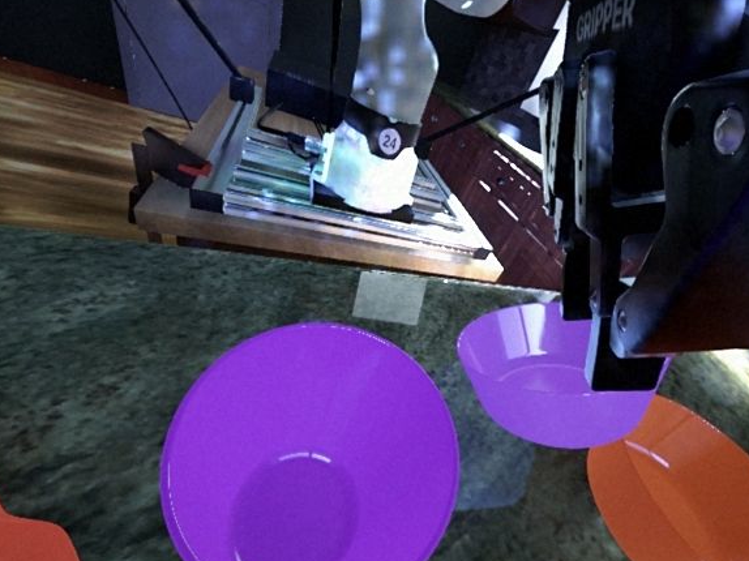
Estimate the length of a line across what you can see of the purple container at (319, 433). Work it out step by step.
Physical size ≈ 7.3 cm
Opposite edges: (160, 472), (459, 472)
Apparent size = 459 - 160 = 299 px
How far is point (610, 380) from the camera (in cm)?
11.3
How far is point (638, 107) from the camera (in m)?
0.064
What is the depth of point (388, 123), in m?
0.441
